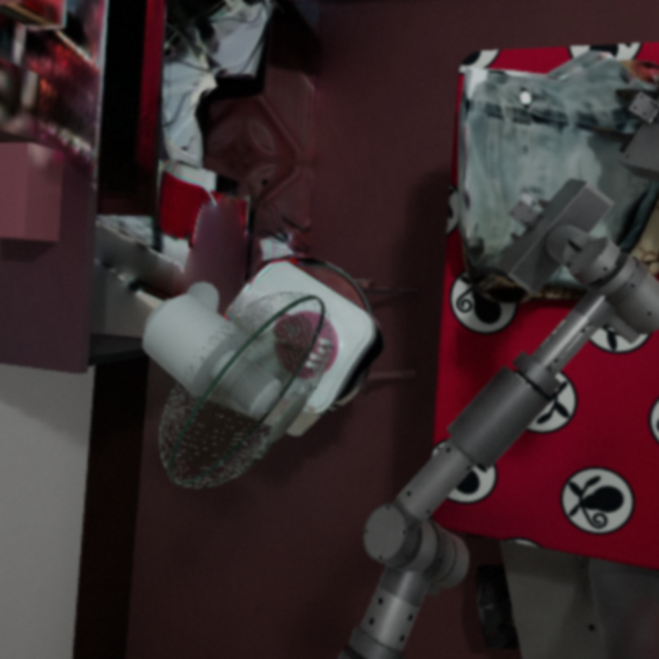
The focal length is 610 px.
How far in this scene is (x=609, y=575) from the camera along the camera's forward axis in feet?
3.670

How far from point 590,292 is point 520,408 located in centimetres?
14.0

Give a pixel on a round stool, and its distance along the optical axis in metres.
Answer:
(343,283), 1.239 metres

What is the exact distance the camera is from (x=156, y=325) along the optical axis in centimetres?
92.7

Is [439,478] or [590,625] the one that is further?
[590,625]

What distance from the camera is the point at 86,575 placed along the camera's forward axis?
179.0cm

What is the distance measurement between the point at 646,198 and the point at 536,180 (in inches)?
6.50

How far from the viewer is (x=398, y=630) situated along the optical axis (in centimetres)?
66.8

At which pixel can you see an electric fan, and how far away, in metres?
(249, 375), 0.844 metres

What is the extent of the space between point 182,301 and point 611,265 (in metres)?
0.617

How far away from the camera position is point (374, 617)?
0.676 m

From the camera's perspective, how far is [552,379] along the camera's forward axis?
2.025 feet

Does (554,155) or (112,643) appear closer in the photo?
(554,155)

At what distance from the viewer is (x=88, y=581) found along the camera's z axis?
5.910 feet

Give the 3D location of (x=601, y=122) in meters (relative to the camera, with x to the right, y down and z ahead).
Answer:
(0.412, -0.315, 0.895)

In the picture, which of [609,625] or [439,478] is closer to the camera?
[439,478]

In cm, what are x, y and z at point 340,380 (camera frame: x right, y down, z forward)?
(2.1, 9.8, 122.7)

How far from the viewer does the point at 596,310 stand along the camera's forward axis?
613 millimetres

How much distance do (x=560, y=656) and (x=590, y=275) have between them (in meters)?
1.038
